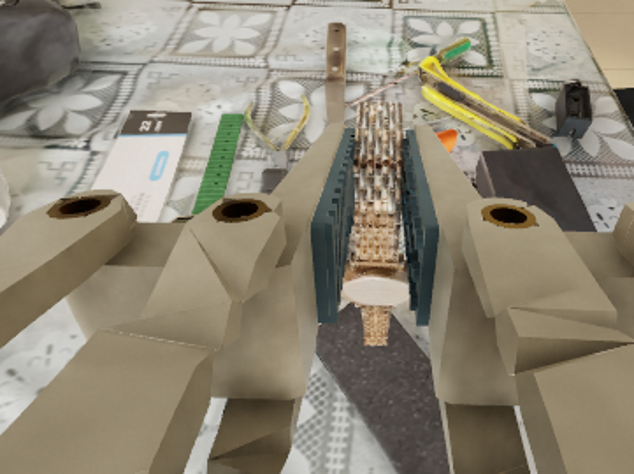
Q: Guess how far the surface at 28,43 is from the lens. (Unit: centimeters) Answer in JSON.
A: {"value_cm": 41.6}
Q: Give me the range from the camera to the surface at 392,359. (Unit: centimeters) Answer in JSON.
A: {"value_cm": 24.9}
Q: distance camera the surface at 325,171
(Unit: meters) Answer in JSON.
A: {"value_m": 0.069}
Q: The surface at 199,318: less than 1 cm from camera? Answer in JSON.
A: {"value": false}
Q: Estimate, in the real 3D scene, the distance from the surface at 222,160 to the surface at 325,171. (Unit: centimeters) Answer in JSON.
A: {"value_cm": 31.6}
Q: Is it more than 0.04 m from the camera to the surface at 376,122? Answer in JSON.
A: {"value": true}
